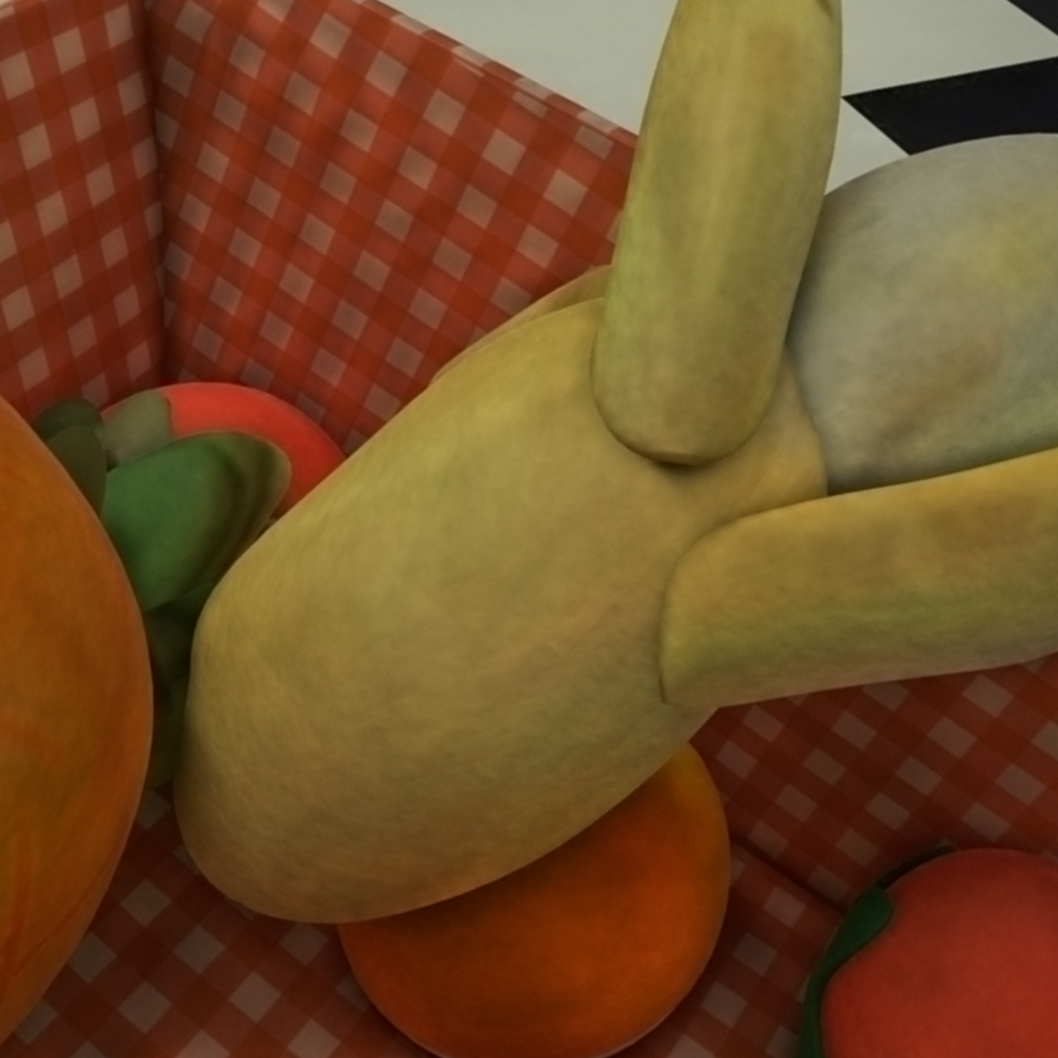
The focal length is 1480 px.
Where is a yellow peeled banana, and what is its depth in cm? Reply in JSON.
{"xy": [922, 321], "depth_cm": 14.2}
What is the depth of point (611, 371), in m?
0.140
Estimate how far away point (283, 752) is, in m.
0.153
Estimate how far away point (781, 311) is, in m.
0.138
